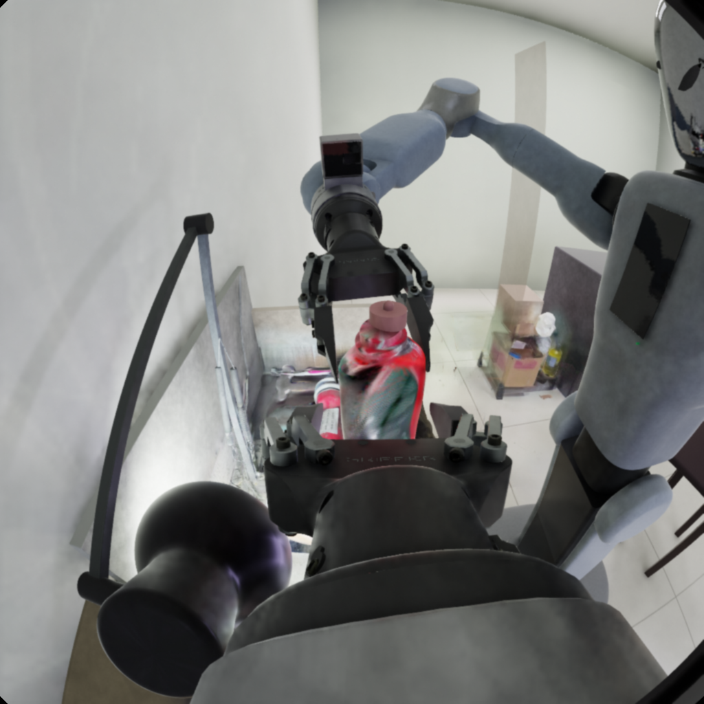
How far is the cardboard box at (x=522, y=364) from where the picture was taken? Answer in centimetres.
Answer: 164.6 centimetres.
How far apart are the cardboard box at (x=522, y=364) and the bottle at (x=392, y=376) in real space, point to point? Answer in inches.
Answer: 66.6 inches.
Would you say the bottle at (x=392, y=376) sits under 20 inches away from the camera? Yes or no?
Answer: Yes.
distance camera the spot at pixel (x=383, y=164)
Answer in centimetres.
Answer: 39.3 centimetres.
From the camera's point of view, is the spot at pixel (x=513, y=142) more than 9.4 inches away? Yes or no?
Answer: Yes.
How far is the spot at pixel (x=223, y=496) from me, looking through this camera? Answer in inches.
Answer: 8.3 inches.
